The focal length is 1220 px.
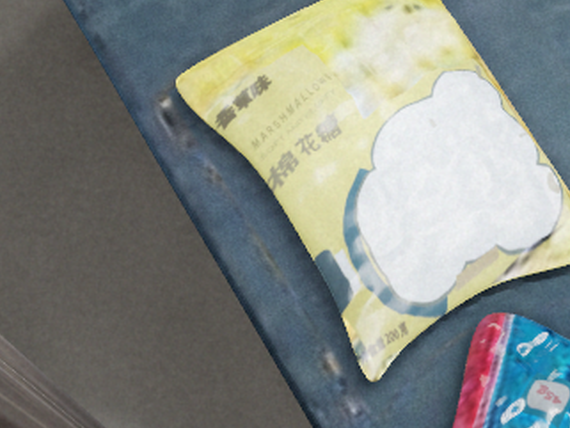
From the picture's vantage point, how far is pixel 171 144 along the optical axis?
2.692 ft

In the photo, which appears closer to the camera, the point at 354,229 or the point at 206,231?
the point at 354,229

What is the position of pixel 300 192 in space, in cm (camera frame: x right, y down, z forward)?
(1.0, -1.3, 76.5)

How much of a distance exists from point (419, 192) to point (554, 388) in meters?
0.143

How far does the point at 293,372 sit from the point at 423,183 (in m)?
0.141

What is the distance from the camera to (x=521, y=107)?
0.807 metres

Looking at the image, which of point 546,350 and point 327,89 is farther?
point 327,89

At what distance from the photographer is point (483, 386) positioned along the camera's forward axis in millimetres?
716

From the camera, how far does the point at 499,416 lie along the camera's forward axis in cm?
70.4

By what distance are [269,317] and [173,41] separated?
0.211 meters

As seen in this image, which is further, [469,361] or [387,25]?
[387,25]

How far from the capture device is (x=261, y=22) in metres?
0.848

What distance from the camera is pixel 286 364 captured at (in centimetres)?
75.9

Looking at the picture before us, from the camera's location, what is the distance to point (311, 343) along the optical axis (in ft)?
2.498

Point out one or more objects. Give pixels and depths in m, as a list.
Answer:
- yellow snack bag (428, 187): 0.749 m

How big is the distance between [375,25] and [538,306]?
20.8 cm

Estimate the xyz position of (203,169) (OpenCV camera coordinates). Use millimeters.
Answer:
(-54, -29, 812)

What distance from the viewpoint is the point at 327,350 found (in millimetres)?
759
